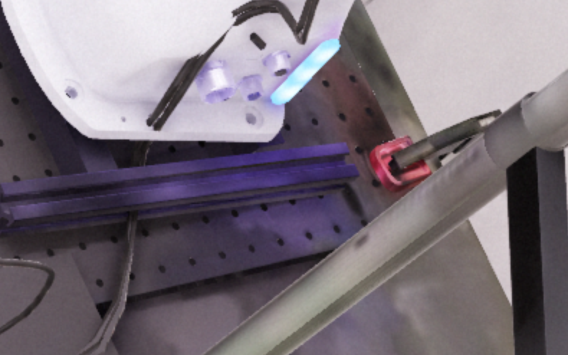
**Guess how far point (127,51) is from the lens. In feet, please. Number only.**
6.2

**What's the distance to point (504,246) from the camera position (feet)? Number only.**
8.3

**Check whether the distance from the camera to point (378,206) exceeds 9 feet. (yes/no)**
no

**Assess if point (430,46) is at a larger distance from the camera than point (29,311). (yes/no)**
yes

**Say whether point (308,345) is located less than 10 feet from the camera that shot this. (yes/no)**
yes

**Find the depth of point (319,53). In feet, please. Number only.**
6.4

